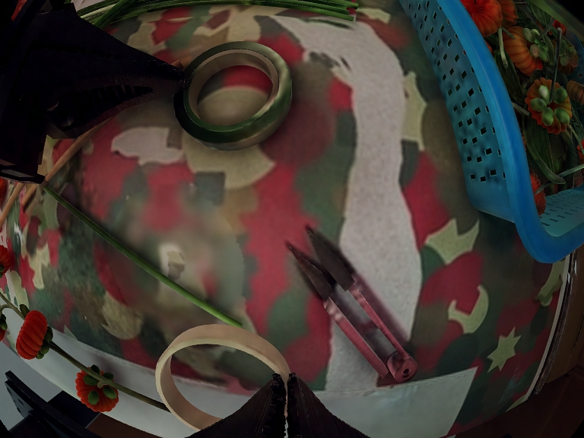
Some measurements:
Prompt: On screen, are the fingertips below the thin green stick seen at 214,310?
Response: Yes.

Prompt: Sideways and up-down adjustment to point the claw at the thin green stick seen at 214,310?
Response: Left 3.8 cm and up 1.3 cm.

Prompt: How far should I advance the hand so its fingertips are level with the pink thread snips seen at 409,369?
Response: About 3.8 cm.

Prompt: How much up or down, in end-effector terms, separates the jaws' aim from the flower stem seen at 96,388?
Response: Down 5.7 cm.

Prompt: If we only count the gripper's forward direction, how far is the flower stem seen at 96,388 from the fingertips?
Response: About 2.9 cm.

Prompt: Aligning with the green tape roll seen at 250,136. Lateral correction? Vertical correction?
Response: Left 1.7 cm and up 9.8 cm.

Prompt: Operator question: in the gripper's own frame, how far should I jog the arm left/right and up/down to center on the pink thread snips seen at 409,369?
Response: Right 6.9 cm and down 2.6 cm.

